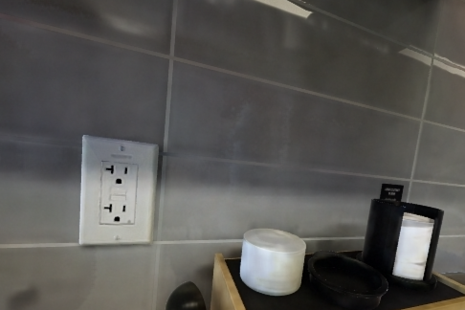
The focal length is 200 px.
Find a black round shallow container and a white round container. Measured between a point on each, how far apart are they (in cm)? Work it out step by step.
Black round shallow container: at (346, 292), depth ≈ 16.7 cm
White round container: at (260, 254), depth ≈ 17.7 cm
Difference across the image ≈ 7.5 cm
Depth difference = 17.7 - 16.7 = 1.0 cm
Straight-line distance = √(difference across the image² + depth difference²) = √(7.5² + 1.0²) = 7.6 cm
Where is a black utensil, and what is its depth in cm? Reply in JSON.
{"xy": [188, 301], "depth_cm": 19.1}
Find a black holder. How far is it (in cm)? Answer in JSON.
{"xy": [408, 236], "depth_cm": 21.4}
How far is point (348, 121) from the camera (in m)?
0.301
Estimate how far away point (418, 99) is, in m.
0.338
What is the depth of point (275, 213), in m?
0.281
